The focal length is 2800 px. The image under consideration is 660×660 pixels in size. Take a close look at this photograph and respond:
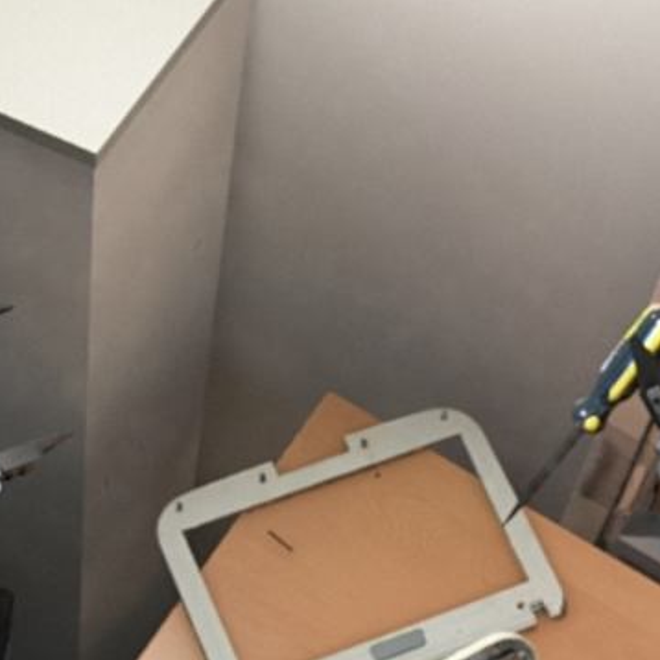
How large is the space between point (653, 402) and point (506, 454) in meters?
0.53

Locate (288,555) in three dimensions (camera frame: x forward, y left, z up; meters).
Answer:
(2.085, 0.031, -0.168)

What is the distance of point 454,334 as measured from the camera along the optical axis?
83.92 inches

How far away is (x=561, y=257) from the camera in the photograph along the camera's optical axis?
1.96 m

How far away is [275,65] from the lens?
196.8cm

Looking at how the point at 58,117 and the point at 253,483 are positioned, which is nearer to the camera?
the point at 58,117

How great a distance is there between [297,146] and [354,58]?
15.1 centimetres

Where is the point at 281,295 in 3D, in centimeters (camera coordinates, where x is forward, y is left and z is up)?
(223.9, 3.9, 2.7)

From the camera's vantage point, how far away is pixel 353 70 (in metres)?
1.92

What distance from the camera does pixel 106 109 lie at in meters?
1.78

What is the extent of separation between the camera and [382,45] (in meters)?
1.87

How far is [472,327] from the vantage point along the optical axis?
2.11 m

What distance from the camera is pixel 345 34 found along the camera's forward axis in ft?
6.19

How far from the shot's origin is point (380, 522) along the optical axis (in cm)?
210.4

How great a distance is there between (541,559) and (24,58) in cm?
57.8

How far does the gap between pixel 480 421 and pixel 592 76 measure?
0.51 m

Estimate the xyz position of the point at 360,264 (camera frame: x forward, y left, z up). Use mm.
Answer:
(2127, -23, 50)

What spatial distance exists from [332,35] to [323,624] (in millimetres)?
447

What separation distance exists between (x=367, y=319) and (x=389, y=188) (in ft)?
0.65
